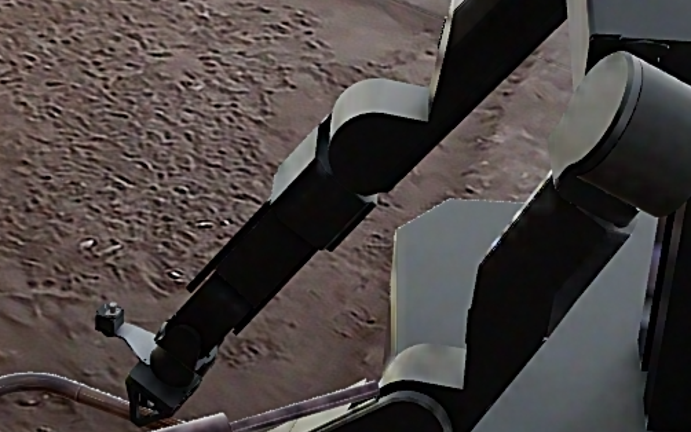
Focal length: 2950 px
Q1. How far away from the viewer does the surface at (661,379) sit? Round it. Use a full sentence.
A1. The camera is separated from the surface at (661,379) by 3.1 m.

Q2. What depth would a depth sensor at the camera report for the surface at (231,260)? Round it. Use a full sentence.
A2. The estimated depth of the surface at (231,260) from the camera is 3.2 m.

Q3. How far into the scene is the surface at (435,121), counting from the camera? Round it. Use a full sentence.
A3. The z-distance from the camera to the surface at (435,121) is 3.1 m.

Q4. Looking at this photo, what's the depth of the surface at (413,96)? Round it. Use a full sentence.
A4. The surface at (413,96) has a depth from the camera of 3.1 m.

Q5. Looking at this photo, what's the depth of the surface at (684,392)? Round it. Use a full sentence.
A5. The surface at (684,392) lies at roughly 3.1 m from the camera.

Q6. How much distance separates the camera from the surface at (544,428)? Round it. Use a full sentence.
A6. The distance from the camera to the surface at (544,428) comes out to 3.1 m.

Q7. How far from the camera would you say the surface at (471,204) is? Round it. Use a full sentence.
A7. The distance from the camera to the surface at (471,204) is 3.4 m.

